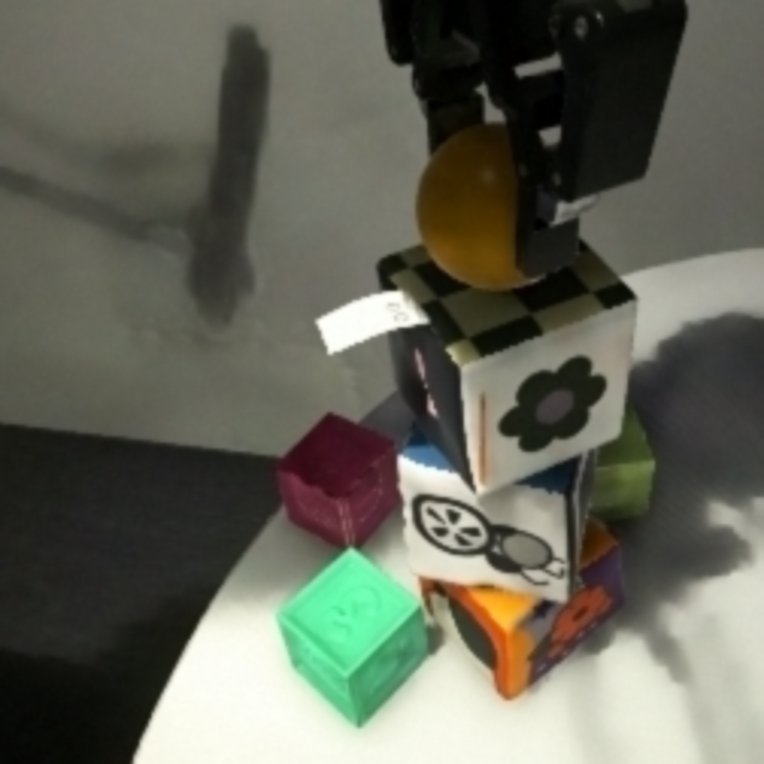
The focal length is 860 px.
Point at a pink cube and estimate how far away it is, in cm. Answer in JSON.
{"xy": [353, 489], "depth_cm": 50.0}
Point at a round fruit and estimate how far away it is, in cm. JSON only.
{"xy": [459, 241], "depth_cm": 29.5}
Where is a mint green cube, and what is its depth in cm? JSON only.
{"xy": [371, 656], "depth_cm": 42.9}
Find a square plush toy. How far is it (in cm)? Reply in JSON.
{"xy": [492, 535], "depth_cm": 38.1}
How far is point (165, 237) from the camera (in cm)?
128.4
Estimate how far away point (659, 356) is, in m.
0.652
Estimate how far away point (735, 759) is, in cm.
42.5
